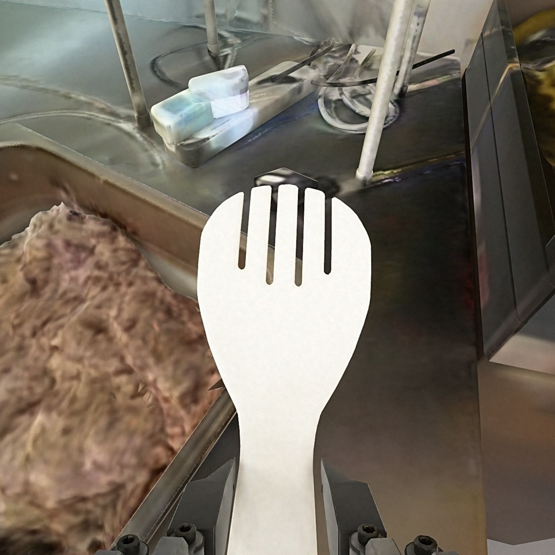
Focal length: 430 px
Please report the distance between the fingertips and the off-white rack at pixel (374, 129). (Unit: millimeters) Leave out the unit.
344
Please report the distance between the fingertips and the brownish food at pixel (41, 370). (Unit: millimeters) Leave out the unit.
212
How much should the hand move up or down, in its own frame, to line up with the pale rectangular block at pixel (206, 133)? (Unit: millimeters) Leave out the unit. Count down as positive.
-229
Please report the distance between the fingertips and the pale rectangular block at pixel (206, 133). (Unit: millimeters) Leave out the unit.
401
